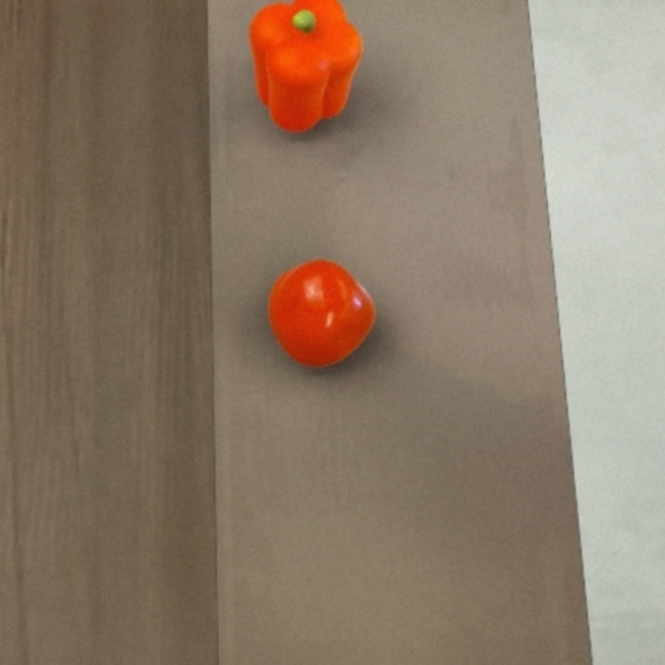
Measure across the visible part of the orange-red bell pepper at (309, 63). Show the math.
Actual span ≈ 5.0 cm
Edges: (255, 72), (361, 56)
Span in the image = √((361 − 255)² + (72 − 56)²) = 107 px
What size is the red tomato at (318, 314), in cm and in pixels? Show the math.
Actual span ≈ 4.6 cm
Edges: (280, 275), (353, 349)
Span in the image = √((353 − 280)² + (349 − 275)²) = 104 px
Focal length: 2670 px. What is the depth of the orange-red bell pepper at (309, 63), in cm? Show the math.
Depth = focal length × actual span ÷ span in the image = 2670 × 5.0 ÷ 107 = 124.8 cm
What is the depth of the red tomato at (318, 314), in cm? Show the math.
Depth = focal length × actual span ÷ span in the image = 2670 × 4.6 ÷ 104 = 118.1 cm
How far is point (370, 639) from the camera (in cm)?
108.6
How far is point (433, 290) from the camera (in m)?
1.175
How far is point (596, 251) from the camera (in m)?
2.156
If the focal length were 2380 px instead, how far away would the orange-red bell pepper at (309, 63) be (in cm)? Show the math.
Depth = focal length × actual span ÷ span in the image = 2380 × 5.0 ÷ 107 = 111.2 cm
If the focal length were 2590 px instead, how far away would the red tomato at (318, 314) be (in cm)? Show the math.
Depth = focal length × actual span ÷ span in the image = 2590 × 4.6 ÷ 104 = 114.6 cm
